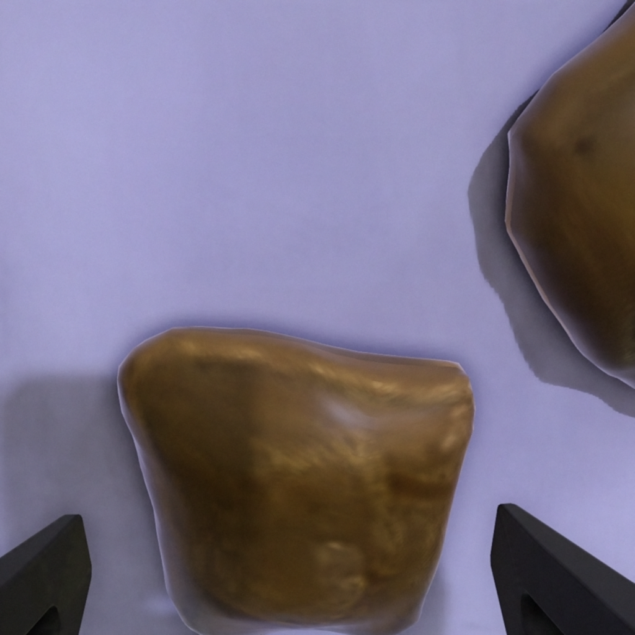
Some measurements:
Input: Estimate the distance from the camera to the spot at pixel (361, 195).
Output: about 10.7cm
Input: What's the z-distance of the spot at pixel (184, 217) from the camera?
Output: about 10.8cm
Input: From where this photo was taken, how far away is the spot at pixel (266, 604)?
Output: about 10.7cm
